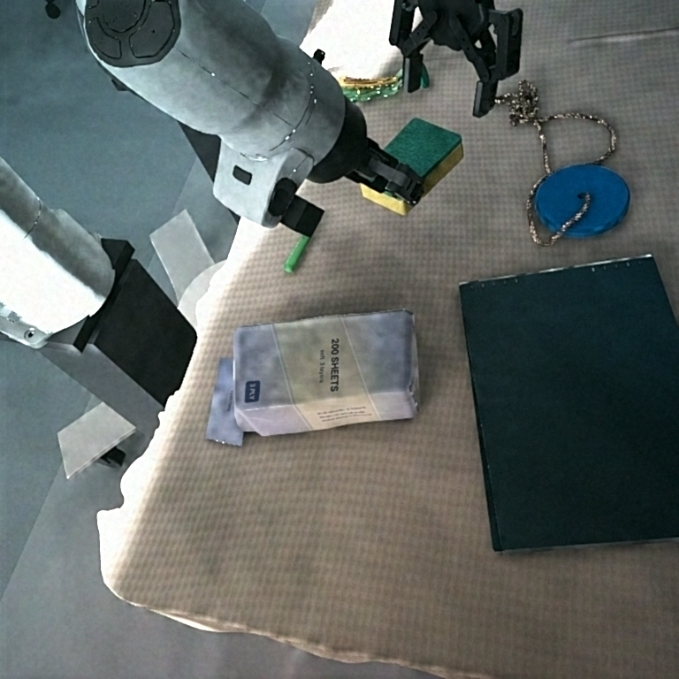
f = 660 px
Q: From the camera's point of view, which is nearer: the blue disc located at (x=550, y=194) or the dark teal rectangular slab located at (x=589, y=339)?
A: The dark teal rectangular slab
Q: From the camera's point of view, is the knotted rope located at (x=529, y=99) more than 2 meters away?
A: No
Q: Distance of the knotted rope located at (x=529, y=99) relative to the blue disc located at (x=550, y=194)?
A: 0.170 meters
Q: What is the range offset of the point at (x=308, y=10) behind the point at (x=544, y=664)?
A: 1.755 meters
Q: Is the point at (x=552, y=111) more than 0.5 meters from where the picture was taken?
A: Yes
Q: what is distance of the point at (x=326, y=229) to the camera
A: 0.870 meters
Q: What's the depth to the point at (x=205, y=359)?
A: 0.812 meters
